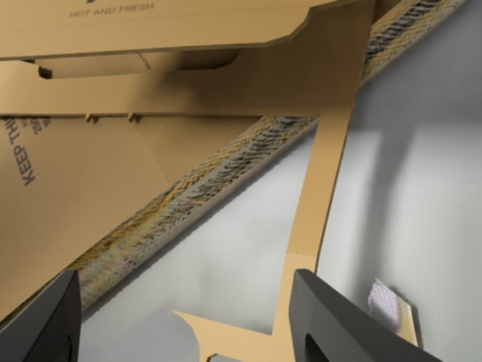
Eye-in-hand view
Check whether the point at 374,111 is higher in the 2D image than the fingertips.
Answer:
yes
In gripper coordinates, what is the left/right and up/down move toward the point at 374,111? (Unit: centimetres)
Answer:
right by 10.2 centimeters, down by 2.5 centimeters
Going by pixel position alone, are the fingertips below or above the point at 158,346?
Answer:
above
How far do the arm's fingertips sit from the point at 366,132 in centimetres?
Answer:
18.4 centimeters
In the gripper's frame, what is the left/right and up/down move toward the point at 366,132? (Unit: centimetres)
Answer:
right by 9.7 centimeters, down by 3.4 centimeters
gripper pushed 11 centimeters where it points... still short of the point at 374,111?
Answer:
yes
